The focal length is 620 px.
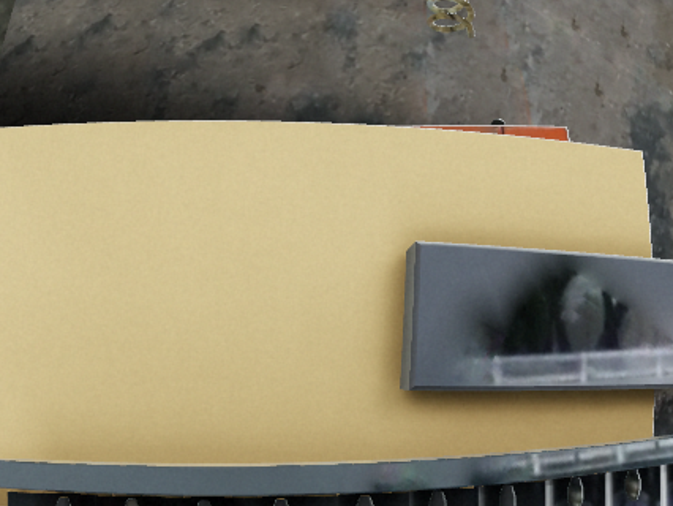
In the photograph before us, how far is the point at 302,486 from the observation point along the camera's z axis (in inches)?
7.42

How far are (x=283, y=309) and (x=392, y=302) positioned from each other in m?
0.044

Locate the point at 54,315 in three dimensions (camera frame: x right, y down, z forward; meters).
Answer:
(-0.116, 0.024, 0.235)

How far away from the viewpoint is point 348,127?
260 mm

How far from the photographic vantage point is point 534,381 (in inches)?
8.80

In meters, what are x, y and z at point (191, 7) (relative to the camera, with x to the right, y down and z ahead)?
(-0.261, -0.463, 1.074)

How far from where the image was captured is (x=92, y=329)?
23.6 centimetres

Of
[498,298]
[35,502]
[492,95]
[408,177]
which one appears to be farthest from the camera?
[492,95]

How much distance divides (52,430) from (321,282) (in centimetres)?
12.6

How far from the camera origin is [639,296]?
9.19 inches

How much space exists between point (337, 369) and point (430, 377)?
0.039 meters

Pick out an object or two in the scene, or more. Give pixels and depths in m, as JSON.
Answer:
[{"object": "small grey box", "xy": [451, 323], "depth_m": 0.225}]

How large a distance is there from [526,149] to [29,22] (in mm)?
1110

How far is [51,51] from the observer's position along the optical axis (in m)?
1.039

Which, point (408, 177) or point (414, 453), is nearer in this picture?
point (414, 453)

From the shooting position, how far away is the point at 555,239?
0.849 feet

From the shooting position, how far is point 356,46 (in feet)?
3.542

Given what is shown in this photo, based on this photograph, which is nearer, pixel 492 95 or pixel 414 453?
pixel 414 453
